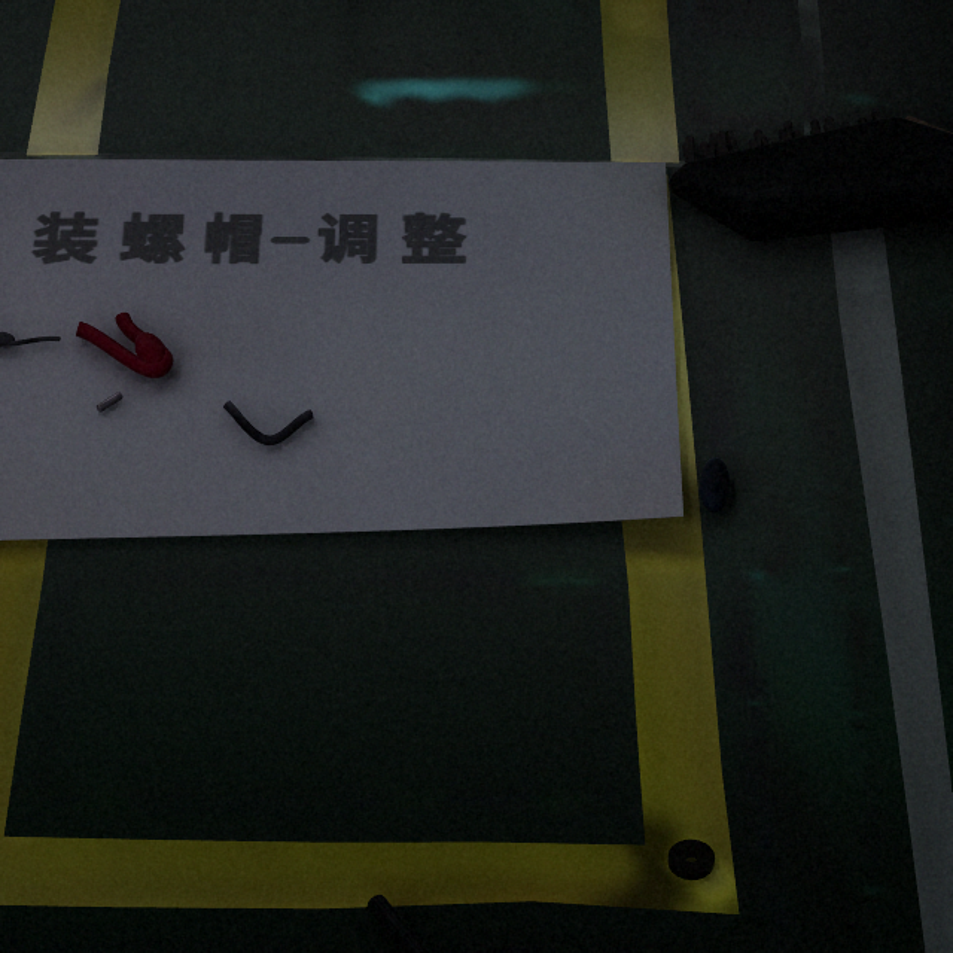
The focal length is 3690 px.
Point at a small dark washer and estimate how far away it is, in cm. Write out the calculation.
Location: (682, 846)
Endpoints: (667, 859), (714, 859)
Size in pixels = 714 - 667 = 47 px
Physical size ≈ 1.1 cm
Distance = focal length · physical size / size in pixels = 3690 · 1.1 / 47 = 86.4 cm
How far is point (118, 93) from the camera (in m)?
1.070
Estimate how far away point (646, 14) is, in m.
1.097
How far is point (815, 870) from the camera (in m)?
0.849
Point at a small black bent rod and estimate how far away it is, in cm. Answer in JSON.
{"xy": [252, 434], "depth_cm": 95.3}
